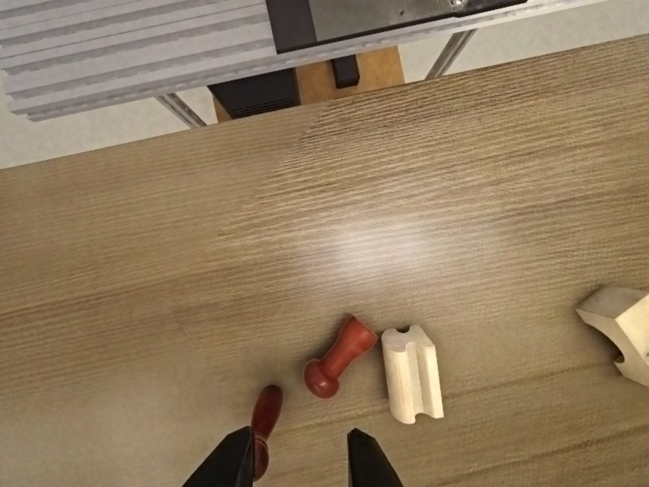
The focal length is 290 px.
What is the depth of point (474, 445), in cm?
21.7
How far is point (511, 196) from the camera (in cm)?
21.4
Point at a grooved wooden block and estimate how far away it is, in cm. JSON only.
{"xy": [417, 391], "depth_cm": 19.1}
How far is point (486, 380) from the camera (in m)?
0.216
